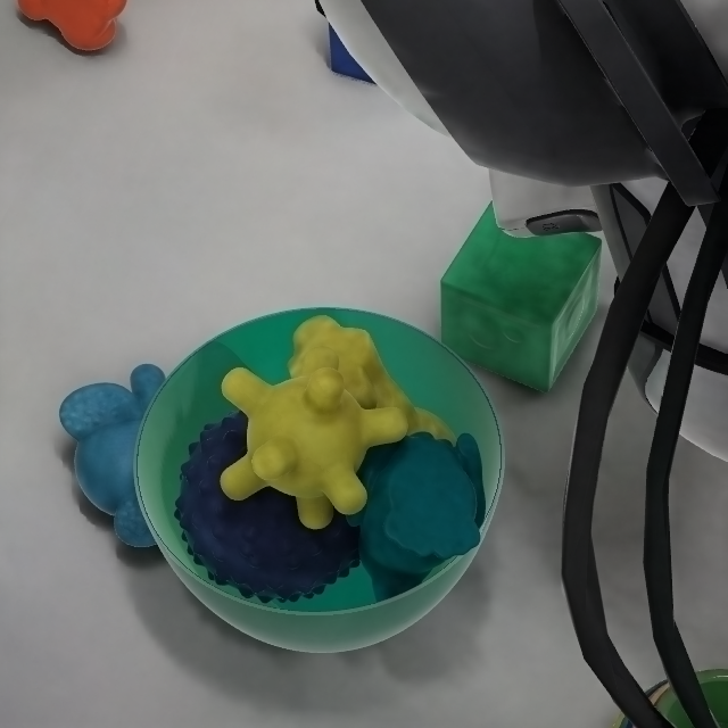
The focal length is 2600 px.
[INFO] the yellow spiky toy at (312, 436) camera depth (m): 1.011
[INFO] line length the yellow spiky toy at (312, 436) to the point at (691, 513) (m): 0.210
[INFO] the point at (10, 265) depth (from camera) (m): 1.228
